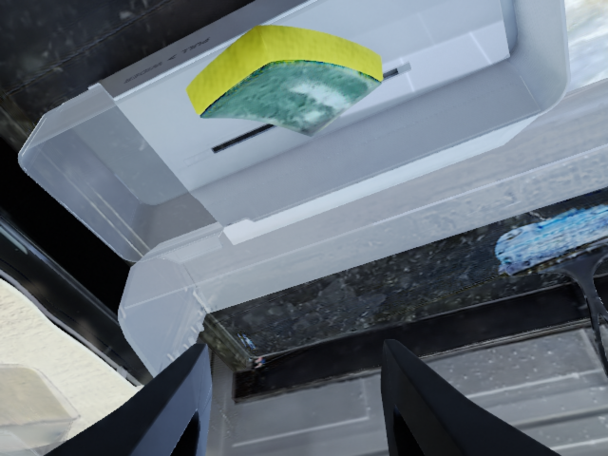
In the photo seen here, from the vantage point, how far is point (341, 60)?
0.306m

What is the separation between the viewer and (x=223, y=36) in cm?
28.9

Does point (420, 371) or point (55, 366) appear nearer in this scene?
point (420, 371)

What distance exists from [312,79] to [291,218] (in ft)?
0.371

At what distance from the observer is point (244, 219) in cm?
38.1

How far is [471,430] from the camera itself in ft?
0.224

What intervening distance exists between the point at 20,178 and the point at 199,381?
480mm

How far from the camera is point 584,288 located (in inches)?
20.14

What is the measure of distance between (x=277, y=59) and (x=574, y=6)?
1.190 ft

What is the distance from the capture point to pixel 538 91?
33.5 cm

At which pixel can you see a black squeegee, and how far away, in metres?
(588, 263), 0.517 metres

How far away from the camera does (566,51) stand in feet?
0.968

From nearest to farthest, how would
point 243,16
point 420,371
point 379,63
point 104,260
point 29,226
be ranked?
1. point 420,371
2. point 243,16
3. point 379,63
4. point 29,226
5. point 104,260

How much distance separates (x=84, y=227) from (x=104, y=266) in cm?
5.0

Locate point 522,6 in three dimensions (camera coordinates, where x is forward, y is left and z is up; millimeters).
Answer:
(330, -146, 148)

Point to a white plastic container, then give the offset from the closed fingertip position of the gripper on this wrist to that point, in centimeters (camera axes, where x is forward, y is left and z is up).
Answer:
(548, 60), offset (21.1, -16.2, 14.1)

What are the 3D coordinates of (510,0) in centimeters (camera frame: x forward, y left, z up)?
(34.0, -14.2, 15.6)

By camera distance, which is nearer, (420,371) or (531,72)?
(420,371)

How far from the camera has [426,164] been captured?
0.351 meters
